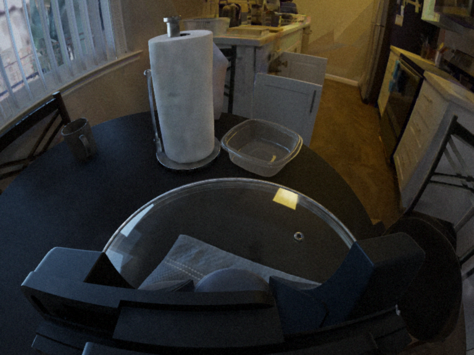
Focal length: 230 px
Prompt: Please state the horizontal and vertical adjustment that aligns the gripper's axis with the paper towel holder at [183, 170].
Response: left: 9.6 cm and down: 6.3 cm

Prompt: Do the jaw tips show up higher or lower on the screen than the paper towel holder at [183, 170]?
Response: lower

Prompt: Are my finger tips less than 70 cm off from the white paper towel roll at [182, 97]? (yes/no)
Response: yes

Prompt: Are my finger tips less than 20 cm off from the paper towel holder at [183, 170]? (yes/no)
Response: no

